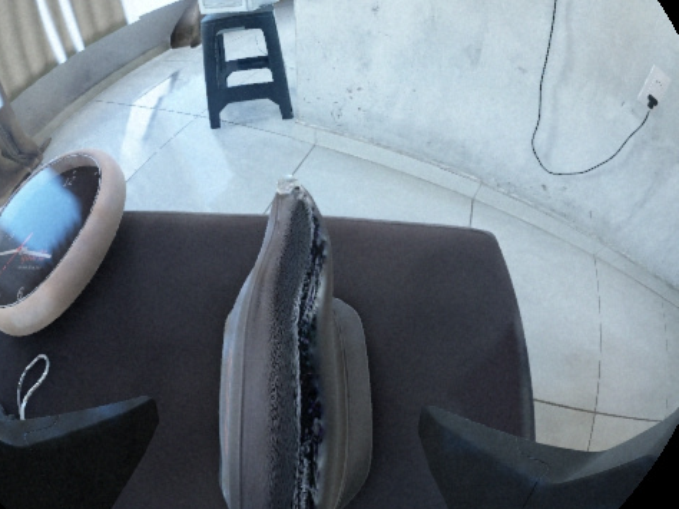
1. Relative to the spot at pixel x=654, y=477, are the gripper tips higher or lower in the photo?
The gripper tips are higher in the photo.
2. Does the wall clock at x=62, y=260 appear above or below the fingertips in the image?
The wall clock at x=62, y=260 appears above the fingertips in the image.
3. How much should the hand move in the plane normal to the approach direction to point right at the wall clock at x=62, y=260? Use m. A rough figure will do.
You'd move 0.21 meters to the left and 0.04 meters up.
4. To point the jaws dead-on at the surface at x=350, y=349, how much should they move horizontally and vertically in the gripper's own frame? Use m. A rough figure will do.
To center the surface at x=350, y=349 on the tool axis, the gripper moves 0.03 meters to the right and 0.01 meters down.
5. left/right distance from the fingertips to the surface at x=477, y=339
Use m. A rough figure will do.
About 0.14 meters to the right.
